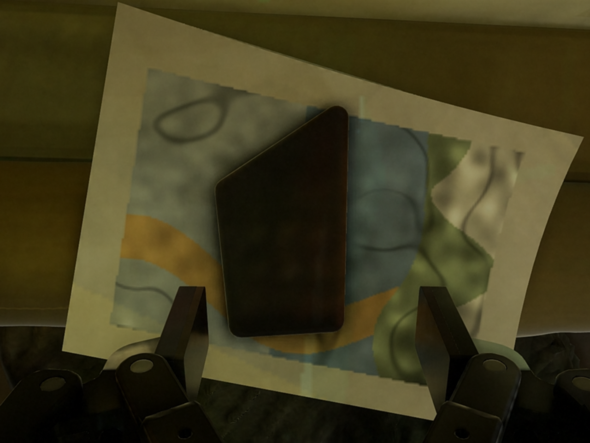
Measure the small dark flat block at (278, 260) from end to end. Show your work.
Physical span ≈ 7.7 cm
Edges: (277, 335), (282, 138)
Span in pixels = √((282 − 277)² + (335 − 138)²) = 197 px
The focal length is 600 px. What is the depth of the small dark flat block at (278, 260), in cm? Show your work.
Depth = focal length × physical span ÷ span in pixels = 600 × 7.7 ÷ 197 = 23.5 cm
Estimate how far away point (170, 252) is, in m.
0.239
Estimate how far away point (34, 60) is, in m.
0.291
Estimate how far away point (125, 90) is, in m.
0.236
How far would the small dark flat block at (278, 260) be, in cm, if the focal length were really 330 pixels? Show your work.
Depth = focal length × physical span ÷ span in pixels = 330 × 7.7 ÷ 197 = 12.9 cm
